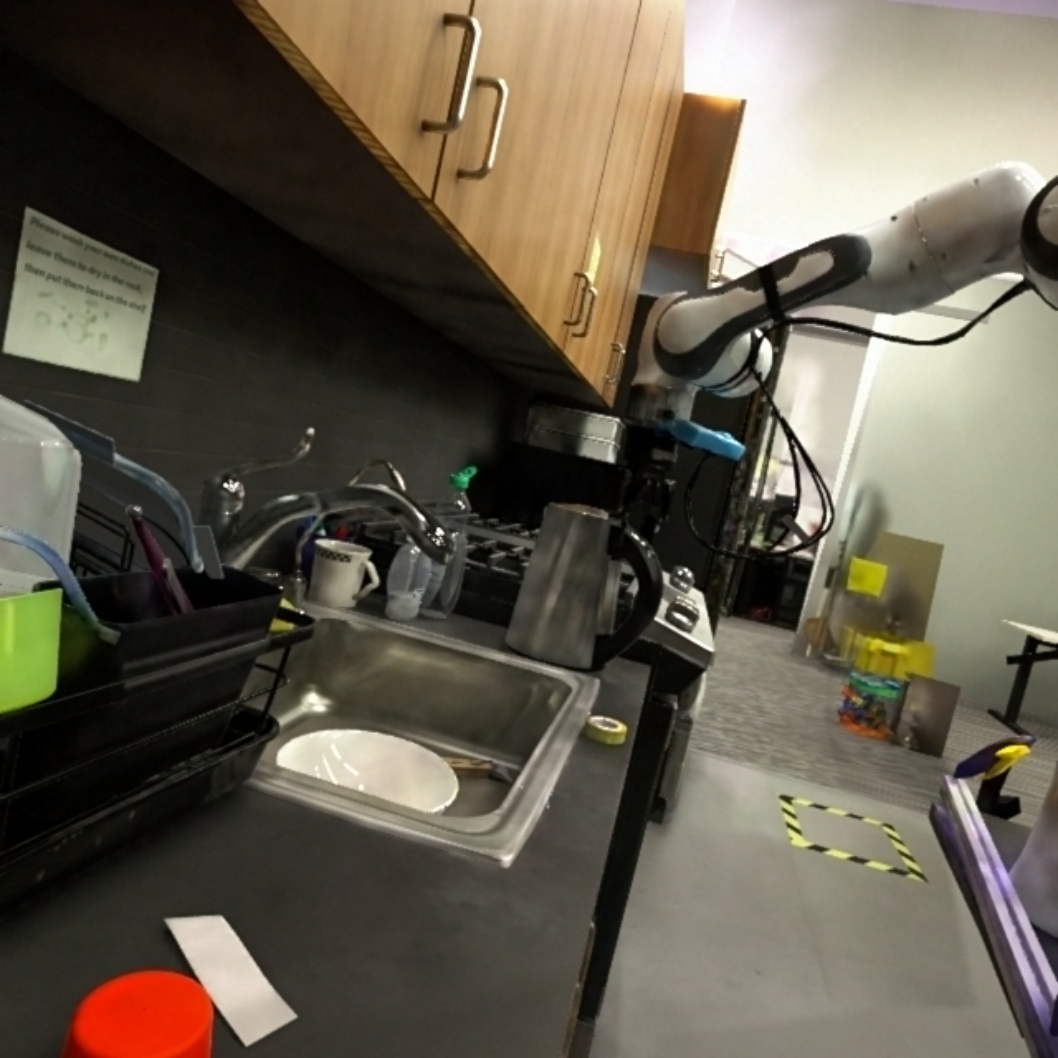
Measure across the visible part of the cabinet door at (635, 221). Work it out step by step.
True span: about 106.7 cm
Opposite edges: (594, 393), (684, 24)
Span in the image = sqrt((684 - 594)^2 + (393 - 24)^2) = 380 px
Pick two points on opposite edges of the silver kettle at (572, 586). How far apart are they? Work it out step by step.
True span: about 19.7 cm
Opposite edges: (525, 572), (657, 612)
Span in the image = sqrt((657 - 525)^2 + (612 - 572)^2) = 138 px
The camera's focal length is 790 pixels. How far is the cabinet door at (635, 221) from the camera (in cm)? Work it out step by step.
Distance = focal length * true span / span in the image = 790 * 106.7 / 380 = 221.8 cm
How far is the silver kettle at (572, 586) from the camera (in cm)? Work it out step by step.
Distance = focal length * true span / span in the image = 790 * 19.7 / 138 = 112.8 cm
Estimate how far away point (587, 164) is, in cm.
143.9
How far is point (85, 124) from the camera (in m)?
0.73
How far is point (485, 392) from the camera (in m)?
2.21
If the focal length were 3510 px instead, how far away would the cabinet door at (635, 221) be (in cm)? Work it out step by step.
Distance = focal length * true span / span in the image = 3510 * 106.7 / 380 = 985.6 cm
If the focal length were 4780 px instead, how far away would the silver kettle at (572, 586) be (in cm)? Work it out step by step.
Distance = focal length * true span / span in the image = 4780 * 19.7 / 138 = 682.4 cm
